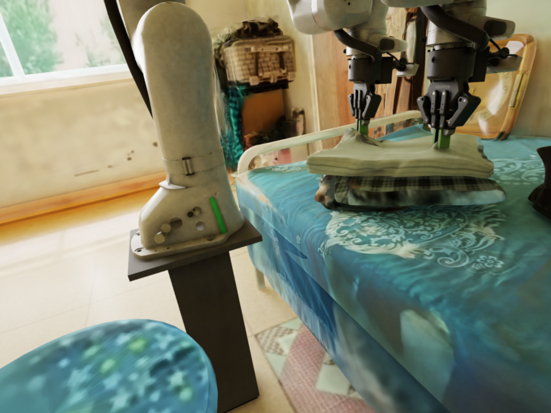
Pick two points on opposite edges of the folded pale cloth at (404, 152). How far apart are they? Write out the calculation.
Actual span ≈ 34.4 cm
Edges: (316, 151), (485, 154)
Span in pixels = √((485 − 316)² + (154 − 151)²) = 169 px
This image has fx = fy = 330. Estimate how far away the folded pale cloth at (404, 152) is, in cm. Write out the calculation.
Distance = focal length × actual span / span in pixels = 330 × 34.4 / 169 = 67.2 cm
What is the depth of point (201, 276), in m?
0.632
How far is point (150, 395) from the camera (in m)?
0.301
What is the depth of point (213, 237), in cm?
59.7
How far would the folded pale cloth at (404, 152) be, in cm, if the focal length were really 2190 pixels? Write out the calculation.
Distance = focal length × actual span / span in pixels = 2190 × 34.4 / 169 = 445.8 cm
